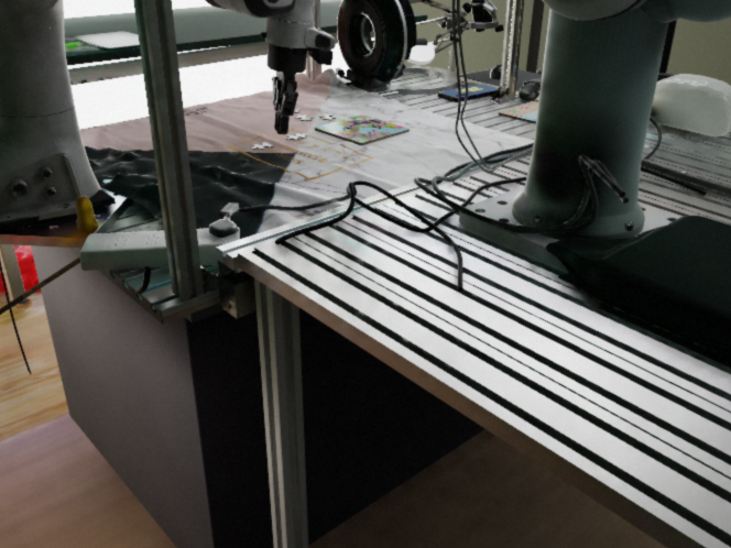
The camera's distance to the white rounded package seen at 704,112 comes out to fifty-two inches.
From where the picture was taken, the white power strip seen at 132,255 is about thirty-nine inches away.
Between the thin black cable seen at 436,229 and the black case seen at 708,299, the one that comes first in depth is the black case.
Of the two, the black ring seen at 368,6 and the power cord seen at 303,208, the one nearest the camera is the power cord.
